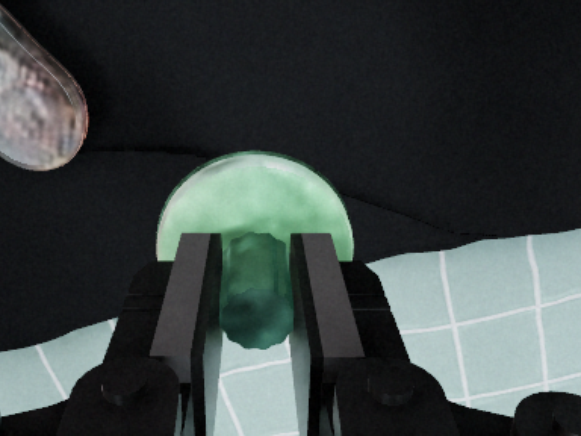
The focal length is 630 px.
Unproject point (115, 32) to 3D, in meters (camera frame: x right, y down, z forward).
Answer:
(-0.063, -0.067, 0.227)

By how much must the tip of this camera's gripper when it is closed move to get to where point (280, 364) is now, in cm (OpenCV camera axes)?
(0.1, 5.6, 19.5)

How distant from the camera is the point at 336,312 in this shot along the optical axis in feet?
0.283

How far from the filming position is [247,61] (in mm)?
233

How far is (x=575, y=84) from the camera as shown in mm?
244

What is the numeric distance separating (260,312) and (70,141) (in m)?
0.152

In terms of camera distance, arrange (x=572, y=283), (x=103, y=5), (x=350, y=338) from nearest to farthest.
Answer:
1. (x=350, y=338)
2. (x=103, y=5)
3. (x=572, y=283)

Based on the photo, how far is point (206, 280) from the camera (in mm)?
93

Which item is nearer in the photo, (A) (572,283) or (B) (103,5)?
(B) (103,5)

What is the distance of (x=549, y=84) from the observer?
0.244 m

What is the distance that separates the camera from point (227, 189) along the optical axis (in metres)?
0.115

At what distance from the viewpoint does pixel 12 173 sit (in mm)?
247

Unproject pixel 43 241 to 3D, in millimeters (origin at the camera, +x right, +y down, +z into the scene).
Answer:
(-103, 10, 260)

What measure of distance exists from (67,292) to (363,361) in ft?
0.722

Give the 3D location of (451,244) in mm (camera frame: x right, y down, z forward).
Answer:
(67, 11, 270)

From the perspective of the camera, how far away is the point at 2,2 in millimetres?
221

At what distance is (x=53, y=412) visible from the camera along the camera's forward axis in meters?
0.073

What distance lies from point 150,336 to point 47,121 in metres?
0.162

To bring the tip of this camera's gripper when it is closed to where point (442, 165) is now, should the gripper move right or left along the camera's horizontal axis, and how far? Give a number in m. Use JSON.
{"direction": "right", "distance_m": 0.066}

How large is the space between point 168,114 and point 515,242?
0.156m

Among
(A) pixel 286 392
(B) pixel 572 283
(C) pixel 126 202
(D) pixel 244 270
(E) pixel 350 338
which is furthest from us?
(A) pixel 286 392

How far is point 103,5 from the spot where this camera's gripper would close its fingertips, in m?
0.158

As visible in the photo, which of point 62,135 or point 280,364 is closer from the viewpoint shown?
point 62,135

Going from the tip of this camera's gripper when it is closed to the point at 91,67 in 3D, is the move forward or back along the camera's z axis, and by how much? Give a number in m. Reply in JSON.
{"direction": "forward", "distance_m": 0.124}

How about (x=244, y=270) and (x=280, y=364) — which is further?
(x=280, y=364)

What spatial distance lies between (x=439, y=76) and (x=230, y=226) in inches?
5.78

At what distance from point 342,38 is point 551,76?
0.080 metres
